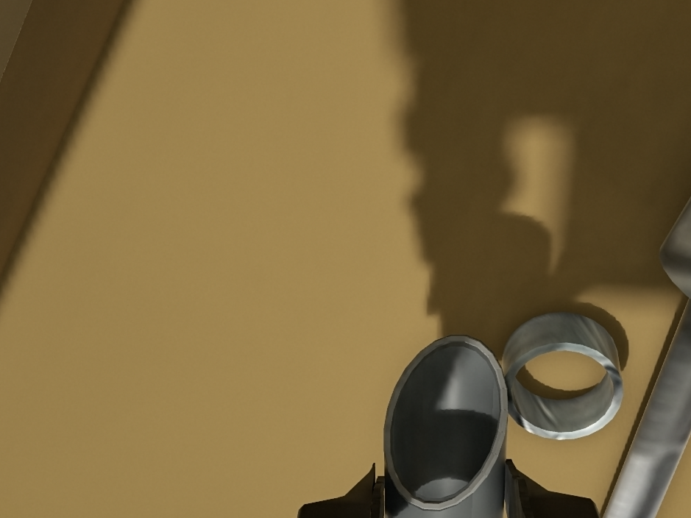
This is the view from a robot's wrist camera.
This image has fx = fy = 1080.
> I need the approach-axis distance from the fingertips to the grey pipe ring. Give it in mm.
23 millimetres
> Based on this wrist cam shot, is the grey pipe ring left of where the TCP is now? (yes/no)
no
